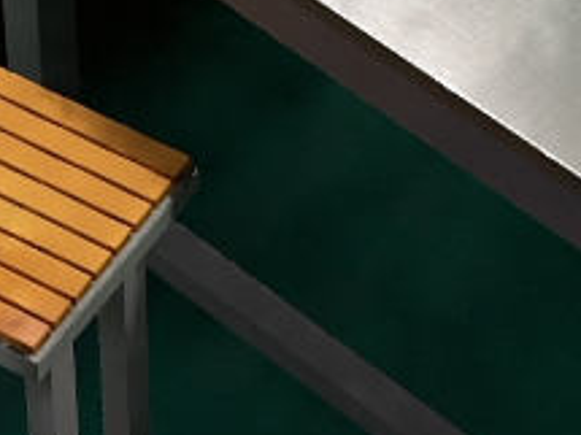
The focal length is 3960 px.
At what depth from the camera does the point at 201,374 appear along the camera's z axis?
3.933 m

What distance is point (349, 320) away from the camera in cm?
397.8

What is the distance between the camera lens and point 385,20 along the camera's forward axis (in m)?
3.175

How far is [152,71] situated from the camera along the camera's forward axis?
418.9 centimetres

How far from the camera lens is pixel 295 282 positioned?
4.008 metres

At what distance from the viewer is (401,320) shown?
3.978 meters

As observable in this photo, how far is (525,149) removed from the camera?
310.5 cm

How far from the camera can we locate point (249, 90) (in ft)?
13.689

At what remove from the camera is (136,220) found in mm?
3392
